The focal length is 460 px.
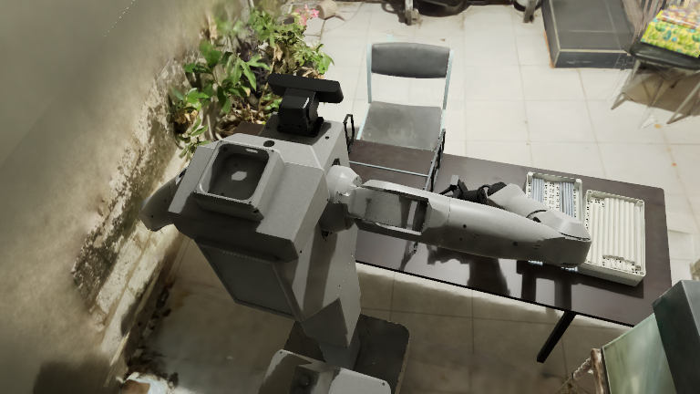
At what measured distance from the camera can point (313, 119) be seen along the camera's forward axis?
1.042 meters

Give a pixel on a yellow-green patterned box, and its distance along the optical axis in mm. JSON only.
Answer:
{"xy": [684, 42], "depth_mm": 2548}

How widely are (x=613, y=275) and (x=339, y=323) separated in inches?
35.02

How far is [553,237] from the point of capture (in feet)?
3.268

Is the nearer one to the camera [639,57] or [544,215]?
[544,215]

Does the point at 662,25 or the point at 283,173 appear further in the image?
the point at 662,25

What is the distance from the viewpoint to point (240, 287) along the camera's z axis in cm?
102.2

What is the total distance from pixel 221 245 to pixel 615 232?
1.322 metres

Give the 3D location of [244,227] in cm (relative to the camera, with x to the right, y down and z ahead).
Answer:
(-18.7, 5.4, 82.1)

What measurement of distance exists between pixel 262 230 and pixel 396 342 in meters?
1.305

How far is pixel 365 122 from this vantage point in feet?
8.591

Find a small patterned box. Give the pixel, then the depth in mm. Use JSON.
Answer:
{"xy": [662, 19], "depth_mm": 2578}

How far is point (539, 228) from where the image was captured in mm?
1002

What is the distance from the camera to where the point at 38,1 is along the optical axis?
1615 millimetres

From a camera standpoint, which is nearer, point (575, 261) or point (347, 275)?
point (575, 261)

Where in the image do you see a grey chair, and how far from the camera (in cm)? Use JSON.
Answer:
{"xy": [417, 57], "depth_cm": 247.6}

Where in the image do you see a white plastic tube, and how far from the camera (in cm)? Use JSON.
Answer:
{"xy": [617, 201], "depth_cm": 163.1}

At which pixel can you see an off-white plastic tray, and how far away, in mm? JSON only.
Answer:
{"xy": [622, 274], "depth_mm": 1458}

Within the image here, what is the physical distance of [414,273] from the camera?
1.591 m

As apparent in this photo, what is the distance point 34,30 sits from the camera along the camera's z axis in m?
1.603

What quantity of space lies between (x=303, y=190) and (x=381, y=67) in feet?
6.125

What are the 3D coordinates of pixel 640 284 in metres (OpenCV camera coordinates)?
(0.934, 0.280, 1.489)
